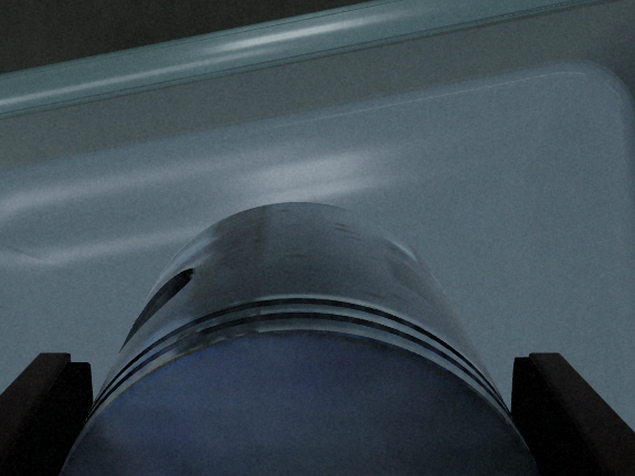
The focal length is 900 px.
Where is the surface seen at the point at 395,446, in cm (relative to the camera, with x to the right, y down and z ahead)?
(0.8, 2.1, 9.2)

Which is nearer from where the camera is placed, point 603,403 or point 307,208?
point 603,403

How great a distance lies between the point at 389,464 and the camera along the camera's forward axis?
3.62 inches

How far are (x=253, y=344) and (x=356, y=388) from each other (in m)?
0.011

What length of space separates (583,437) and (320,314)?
0.108ft

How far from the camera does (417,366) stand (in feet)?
0.298

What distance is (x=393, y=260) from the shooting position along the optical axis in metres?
0.128

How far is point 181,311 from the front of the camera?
10.6 cm

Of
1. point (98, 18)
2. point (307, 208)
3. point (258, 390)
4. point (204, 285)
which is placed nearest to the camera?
point (258, 390)

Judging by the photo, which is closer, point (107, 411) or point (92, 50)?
point (107, 411)

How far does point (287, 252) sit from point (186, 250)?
0.101 feet

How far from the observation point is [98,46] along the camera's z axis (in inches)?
33.12

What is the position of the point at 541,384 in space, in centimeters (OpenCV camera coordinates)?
(2.8, 1.8, 11.3)

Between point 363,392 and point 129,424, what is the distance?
2.4 cm

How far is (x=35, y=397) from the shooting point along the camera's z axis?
0.354 feet

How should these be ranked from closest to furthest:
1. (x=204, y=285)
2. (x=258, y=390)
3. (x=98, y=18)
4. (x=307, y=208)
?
(x=258, y=390) → (x=204, y=285) → (x=307, y=208) → (x=98, y=18)

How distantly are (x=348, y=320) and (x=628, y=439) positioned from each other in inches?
1.33

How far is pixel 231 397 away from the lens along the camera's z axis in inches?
3.56

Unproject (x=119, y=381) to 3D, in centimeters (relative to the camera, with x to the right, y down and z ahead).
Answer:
(-2.1, 1.5, 9.6)

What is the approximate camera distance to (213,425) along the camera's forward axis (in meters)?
0.091

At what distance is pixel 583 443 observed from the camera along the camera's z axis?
0.324ft

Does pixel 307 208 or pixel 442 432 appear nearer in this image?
pixel 442 432
